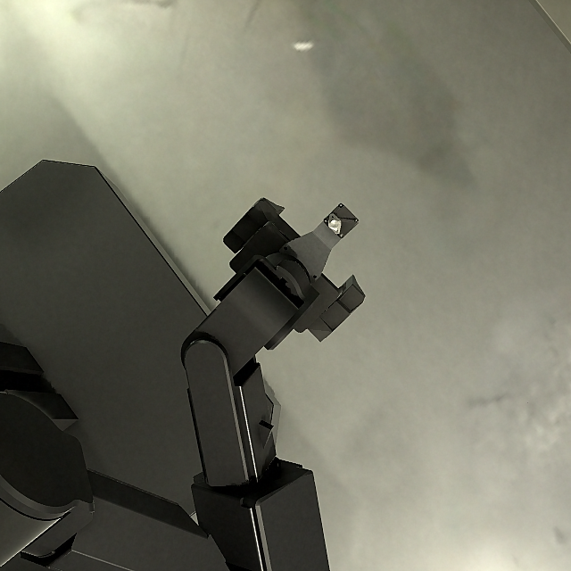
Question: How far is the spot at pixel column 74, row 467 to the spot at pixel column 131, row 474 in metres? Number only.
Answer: 1.06

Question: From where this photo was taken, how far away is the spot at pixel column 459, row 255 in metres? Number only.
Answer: 2.51

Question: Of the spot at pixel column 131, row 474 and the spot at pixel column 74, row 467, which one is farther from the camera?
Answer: spot at pixel column 131, row 474

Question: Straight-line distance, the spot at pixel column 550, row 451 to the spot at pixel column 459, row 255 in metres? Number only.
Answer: 0.37

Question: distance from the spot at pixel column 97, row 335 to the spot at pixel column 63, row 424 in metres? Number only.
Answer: 0.16

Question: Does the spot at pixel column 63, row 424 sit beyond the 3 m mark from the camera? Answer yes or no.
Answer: No

